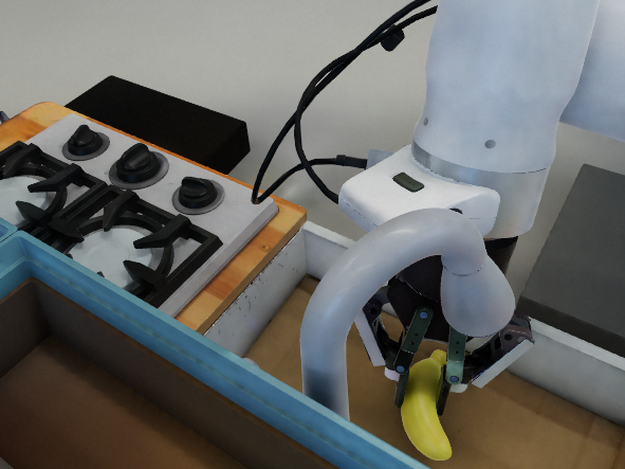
Camera distance of the tap seen at (361,272)?
Options: 10.9 cm | 44.9 cm | 22.1 cm
Answer: 22.1 cm
How far back from the lens is the yellow banana seen at (426,380)?
Options: 82.9 cm | 146.0 cm | 257.1 cm | 47.1 cm
Answer: 47.1 cm
What distance separates the yellow banana seen at (426,380) from the point at (270,31)?
Options: 178.5 cm | 102.1 cm
Answer: 178.5 cm
Out of the stove knob seen at (128,168) and the point at (337,26), which one is the farther away?
Options: the stove knob seen at (128,168) | the point at (337,26)
Answer: the point at (337,26)
Is the separation between the point at (310,215) and the camera under 200 cm?
Options: No | Yes
Answer: Yes
The point at (270,31) — depth?
Options: 724.9 cm | 310.3 cm | 474.3 cm | 203.1 cm
Answer: 203.1 cm
